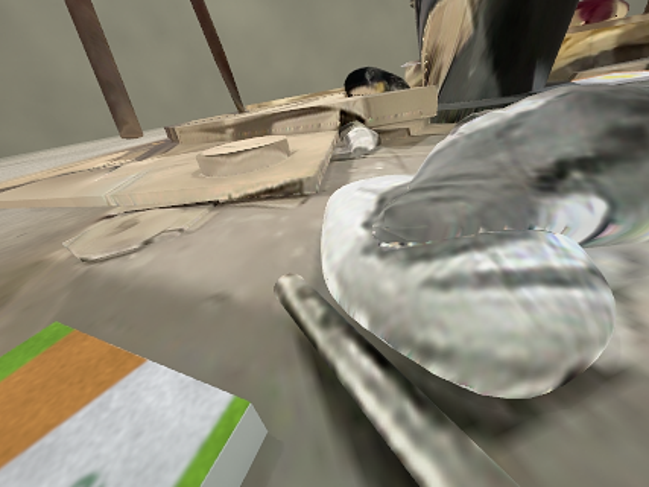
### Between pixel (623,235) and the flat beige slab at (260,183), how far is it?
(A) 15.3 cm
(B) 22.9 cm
B

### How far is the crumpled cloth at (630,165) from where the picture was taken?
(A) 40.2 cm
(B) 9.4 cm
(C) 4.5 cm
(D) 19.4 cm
B

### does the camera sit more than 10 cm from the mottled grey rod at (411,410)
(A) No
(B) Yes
A

